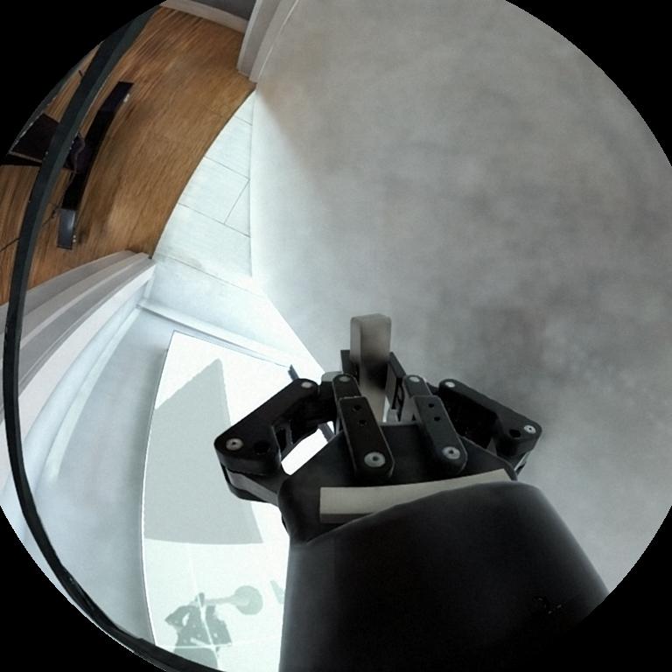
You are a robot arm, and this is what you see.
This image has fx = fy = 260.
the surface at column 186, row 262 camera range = 85.0 cm.
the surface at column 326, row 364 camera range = 37.7 cm.
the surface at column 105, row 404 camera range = 34.7 cm.
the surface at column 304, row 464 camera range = 7.8 cm.
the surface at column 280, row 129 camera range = 41.6 cm.
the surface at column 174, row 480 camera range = 26.5 cm.
